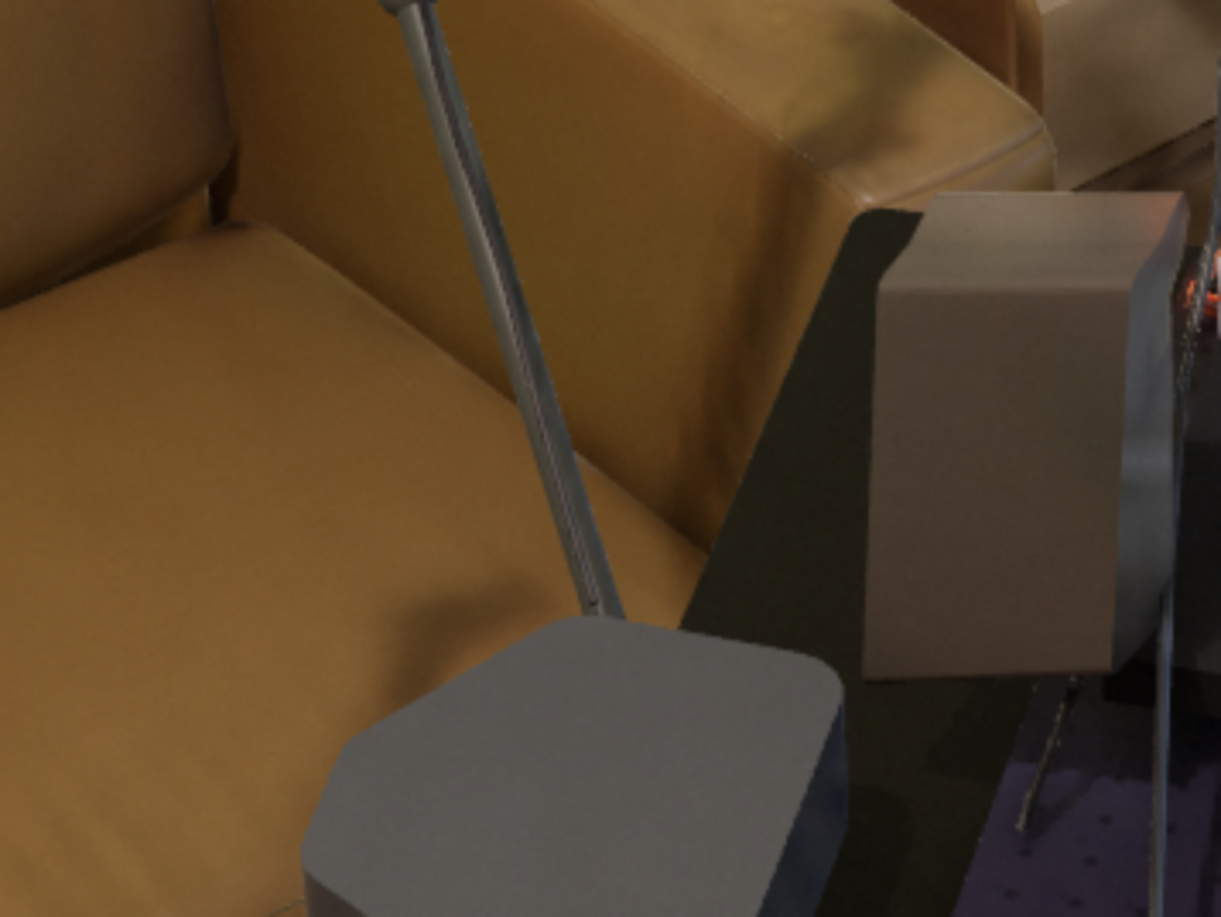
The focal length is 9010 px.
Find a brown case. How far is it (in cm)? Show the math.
Location: (1031, 350)
Edges: (1016, 677), (1035, 191)
Span in the image = √((1035 - 1016)² + (677 - 191)²) = 486 px
Physical span ≈ 19.2 cm
Depth = focal length · physical span / span in the image = 9010 · 19.2 / 486 = 356.0 cm
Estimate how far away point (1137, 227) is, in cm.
335.7
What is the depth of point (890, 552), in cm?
343.7
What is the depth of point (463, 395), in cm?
425.7
